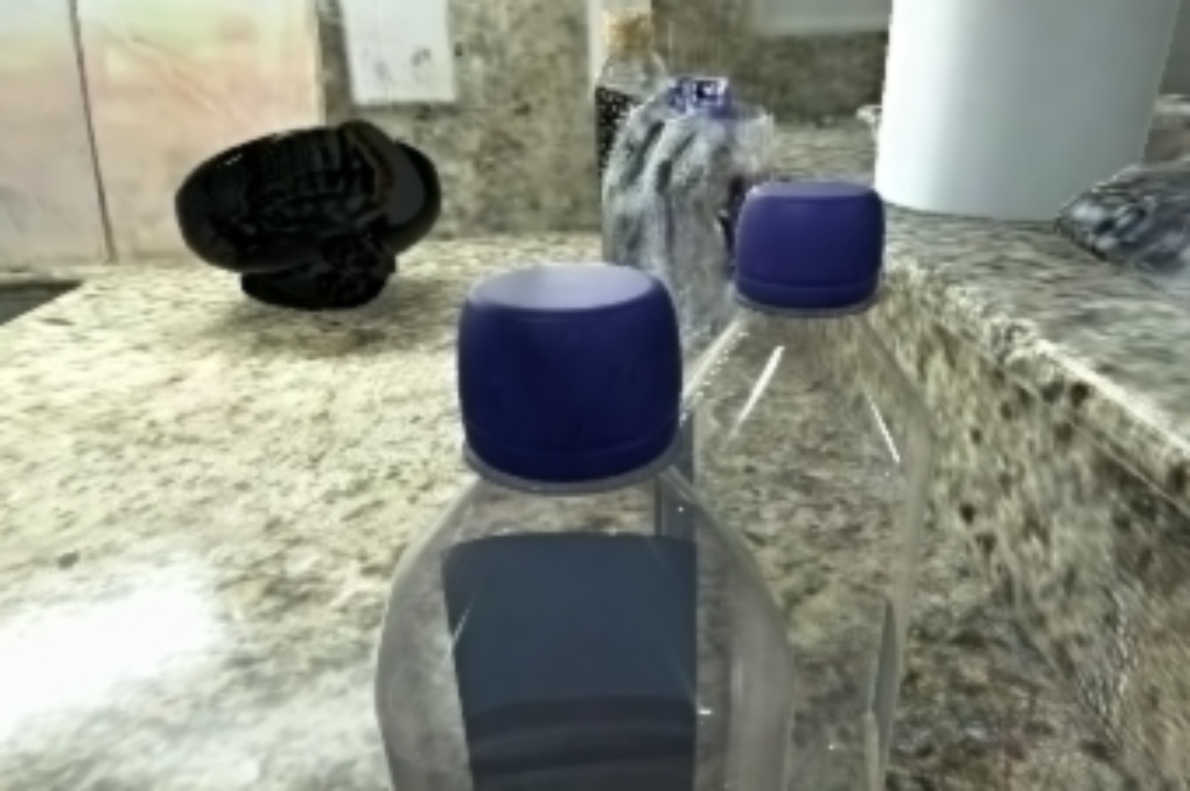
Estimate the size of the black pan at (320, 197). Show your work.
True size ≈ 20.8 cm
Edge pixels: (182, 241), (440, 200)
Size in pixels = √((440 - 182)² + (241 - 200)²) = 261 px
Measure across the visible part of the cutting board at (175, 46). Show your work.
True size ≈ 23.9 cm
Edge pixels: (84, 56), (318, 32)
Size in pixels = √((318 - 84)² + (56 - 32)²) = 235 px
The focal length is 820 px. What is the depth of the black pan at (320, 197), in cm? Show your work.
Distance from the camera = focal length × true size / size in pixels = 820 × 20.8 / 261 = 65.3 cm
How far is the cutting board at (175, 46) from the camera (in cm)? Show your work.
Distance from the camera = focal length × true size / size in pixels = 820 × 23.9 / 235 = 83.4 cm
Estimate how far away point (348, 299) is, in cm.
71.5
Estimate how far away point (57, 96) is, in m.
0.857
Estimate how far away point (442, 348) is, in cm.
62.9
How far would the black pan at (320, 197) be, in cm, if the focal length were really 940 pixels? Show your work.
Distance from the camera = focal length × true size / size in pixels = 940 × 20.8 / 261 = 74.9 cm
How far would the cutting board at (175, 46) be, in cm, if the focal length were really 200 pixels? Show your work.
Distance from the camera = focal length × true size / size in pixels = 200 × 23.9 / 235 = 20.3 cm
